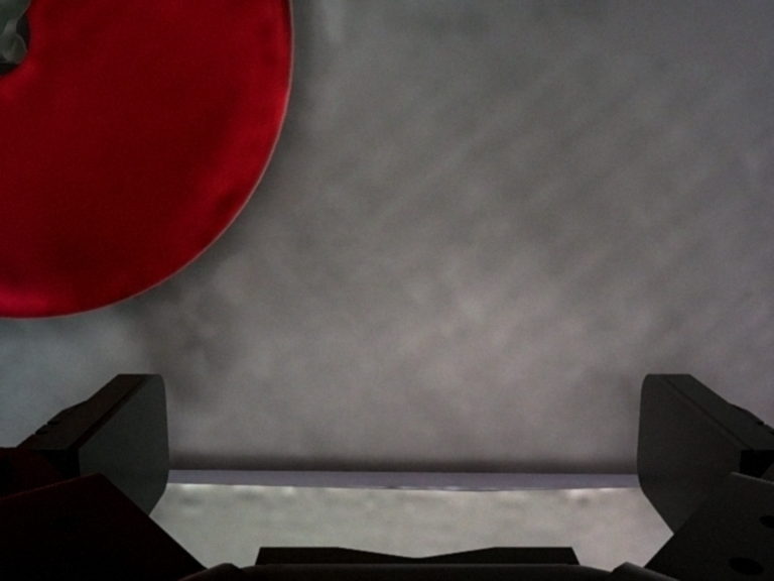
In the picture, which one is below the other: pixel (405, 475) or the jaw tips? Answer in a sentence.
Pixel (405, 475) appears below the jaw tips in the picture.

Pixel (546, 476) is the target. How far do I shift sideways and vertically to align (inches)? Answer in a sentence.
Relative to where the gripper currently aims, pixel (546, 476) lies 1.2 in right and 0.6 in down.

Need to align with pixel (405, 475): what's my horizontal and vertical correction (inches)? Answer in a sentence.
For a straight-on approach to pixel (405, 475), shift the end effector 0.0 in right and 0.6 in down.

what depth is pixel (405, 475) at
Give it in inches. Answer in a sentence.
In camera coordinates, pixel (405, 475) has a depth of 5.9 in.

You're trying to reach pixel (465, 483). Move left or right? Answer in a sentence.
To center on pixel (465, 483), the arm must translate right.

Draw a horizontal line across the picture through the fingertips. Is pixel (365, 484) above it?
No.

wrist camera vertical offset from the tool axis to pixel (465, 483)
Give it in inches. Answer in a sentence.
In the wrist view, the vertical jog that puts the tool tip in line with pixel (465, 483) is 0.6 in down.

